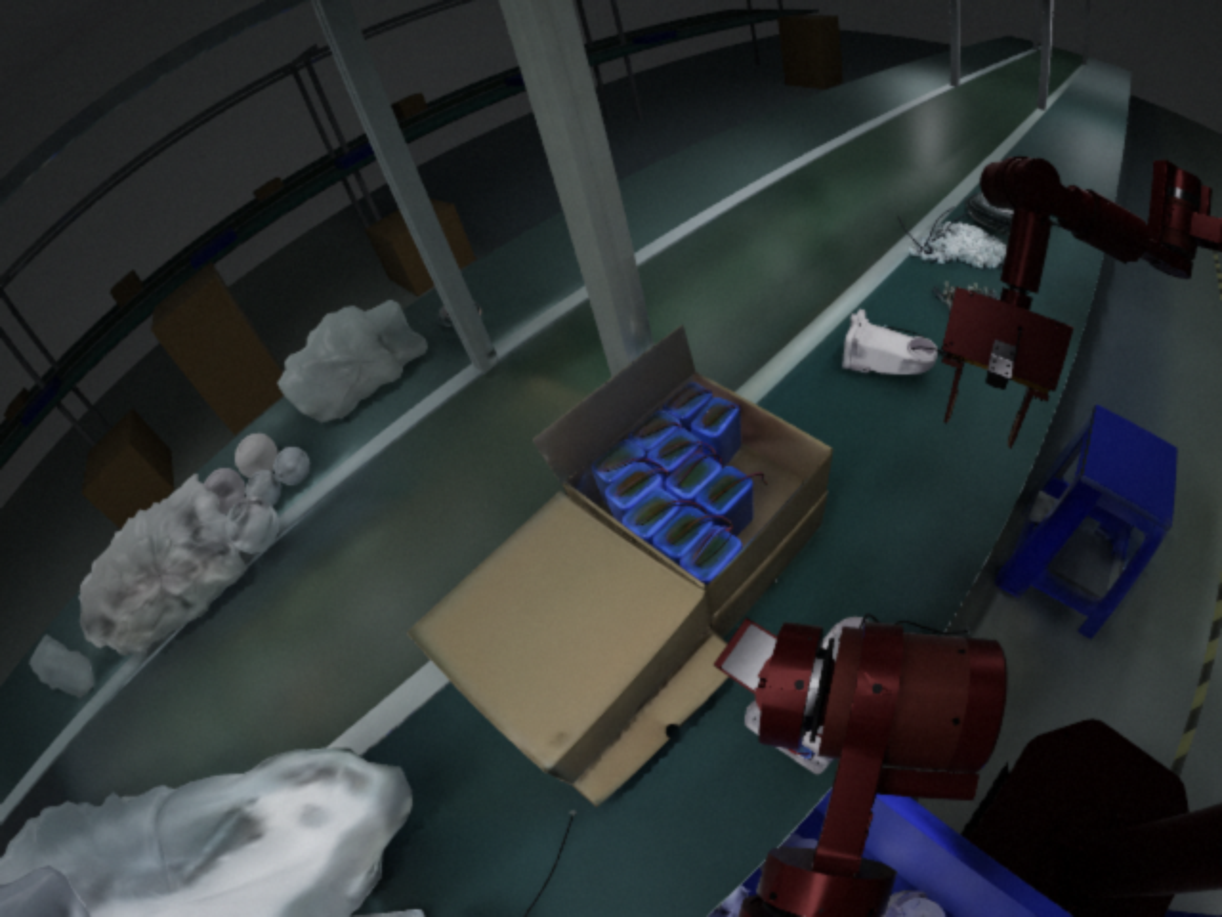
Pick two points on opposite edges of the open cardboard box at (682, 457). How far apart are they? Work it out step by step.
Real size: about 24.8 cm
Endpoints: (599, 387), (782, 541)
Size in pixels = sqrt((782 - 599)^2 + (541 - 387)^2) = 239 px
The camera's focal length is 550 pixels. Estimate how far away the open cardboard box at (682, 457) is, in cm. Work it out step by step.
Depth = focal length * real size / size in pixels = 550 * 24.8 / 239 = 57.1 cm
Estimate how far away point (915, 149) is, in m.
1.37
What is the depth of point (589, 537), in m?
0.54
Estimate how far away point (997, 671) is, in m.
0.17
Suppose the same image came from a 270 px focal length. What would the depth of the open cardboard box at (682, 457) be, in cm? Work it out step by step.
Depth = focal length * real size / size in pixels = 270 * 24.8 / 239 = 28.0 cm
